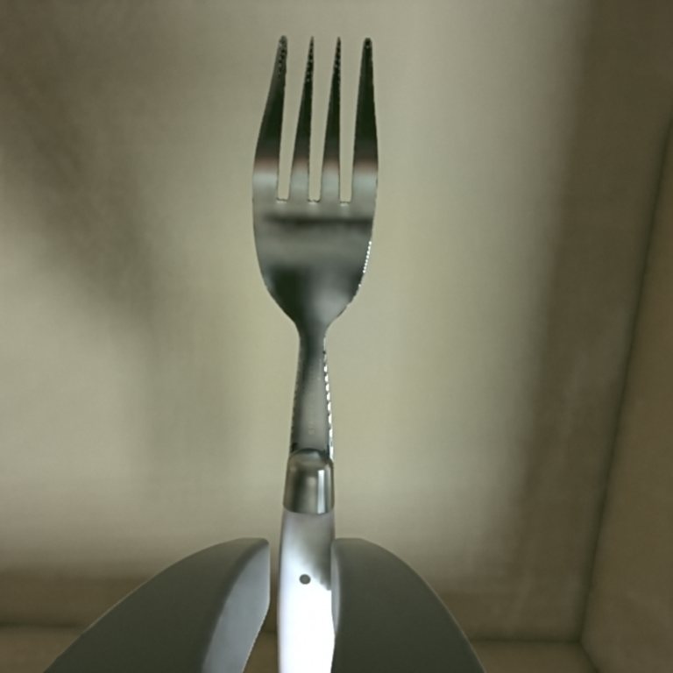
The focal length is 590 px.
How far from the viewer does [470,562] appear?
0.268 metres

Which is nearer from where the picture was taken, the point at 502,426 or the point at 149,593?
the point at 149,593

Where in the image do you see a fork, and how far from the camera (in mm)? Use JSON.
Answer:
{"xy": [319, 258], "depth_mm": 123}

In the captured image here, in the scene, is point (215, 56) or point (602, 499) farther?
point (602, 499)

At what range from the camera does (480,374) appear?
0.817ft

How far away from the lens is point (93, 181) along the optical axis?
227mm

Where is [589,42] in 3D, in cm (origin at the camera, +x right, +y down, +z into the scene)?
(9.6, -11.1, 22.2)

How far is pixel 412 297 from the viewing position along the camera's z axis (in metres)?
0.241

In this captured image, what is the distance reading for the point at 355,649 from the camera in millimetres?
76

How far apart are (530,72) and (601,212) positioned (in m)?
0.062

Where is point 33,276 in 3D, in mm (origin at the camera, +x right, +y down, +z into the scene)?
(-121, -24, 235)

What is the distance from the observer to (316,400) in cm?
14.0

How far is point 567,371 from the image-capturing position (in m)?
0.250

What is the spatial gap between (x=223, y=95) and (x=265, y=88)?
0.62 inches

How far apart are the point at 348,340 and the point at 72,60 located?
0.149m

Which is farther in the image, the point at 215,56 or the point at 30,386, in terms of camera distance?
the point at 30,386

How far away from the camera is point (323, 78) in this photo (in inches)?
8.73

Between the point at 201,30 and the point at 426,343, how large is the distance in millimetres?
148
